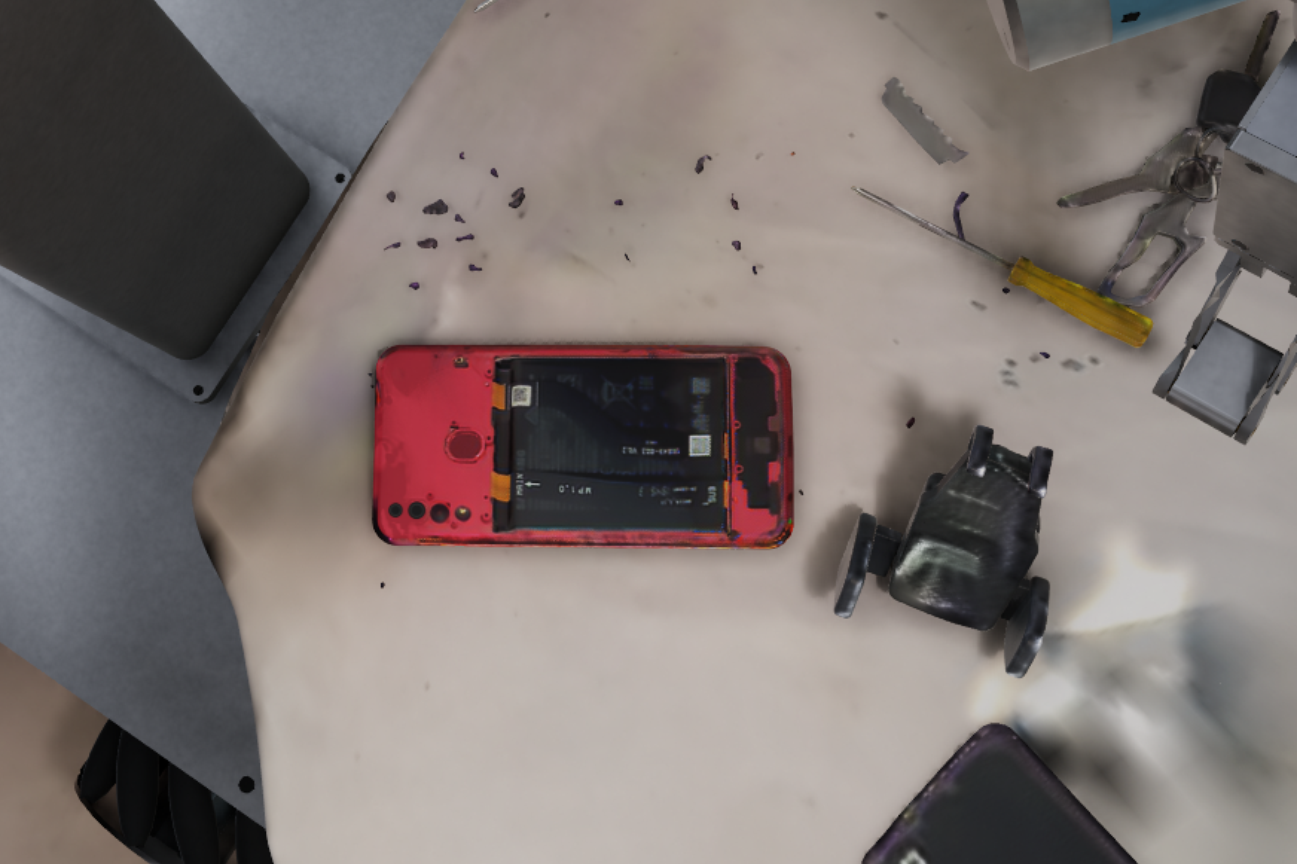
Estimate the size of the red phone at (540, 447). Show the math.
Actual size ≈ 16.7 cm
Opposite edges: (374, 447), (793, 447)
Size in pixels = 793 - 374 = 419 px
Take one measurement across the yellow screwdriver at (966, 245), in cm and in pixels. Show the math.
Actual size ≈ 12.9 cm
Opposite edges: (850, 187), (1147, 336)
Size in pixels = √((1147 - 850)² + (336 - 187)²) = 332 px
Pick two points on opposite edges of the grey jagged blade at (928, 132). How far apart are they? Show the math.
Actual size ≈ 4.1 cm
Opposite edges: (886, 89), (957, 162)
Size in pixels = √((957 - 886)² + (162 - 89)²) = 102 px
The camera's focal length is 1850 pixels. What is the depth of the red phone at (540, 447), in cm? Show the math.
Distance from the camera = focal length × actual size / size in pixels = 1850 × 16.7 / 419 = 73.7 cm
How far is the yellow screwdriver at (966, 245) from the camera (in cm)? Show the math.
Distance from the camera = focal length × actual size / size in pixels = 1850 × 12.9 / 332 = 71.9 cm
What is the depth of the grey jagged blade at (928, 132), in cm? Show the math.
Distance from the camera = focal length × actual size / size in pixels = 1850 × 4.1 / 102 = 74.4 cm
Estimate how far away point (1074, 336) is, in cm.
73.5
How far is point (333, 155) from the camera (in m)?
1.18
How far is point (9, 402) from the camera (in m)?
1.17
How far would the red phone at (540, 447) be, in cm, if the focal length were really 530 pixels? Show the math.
Distance from the camera = focal length × actual size / size in pixels = 530 × 16.7 / 419 = 21.1 cm
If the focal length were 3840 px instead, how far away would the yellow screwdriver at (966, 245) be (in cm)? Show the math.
Distance from the camera = focal length × actual size / size in pixels = 3840 × 12.9 / 332 = 149.2 cm
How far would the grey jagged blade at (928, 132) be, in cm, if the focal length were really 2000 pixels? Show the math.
Distance from the camera = focal length × actual size / size in pixels = 2000 × 4.1 / 102 = 80.4 cm
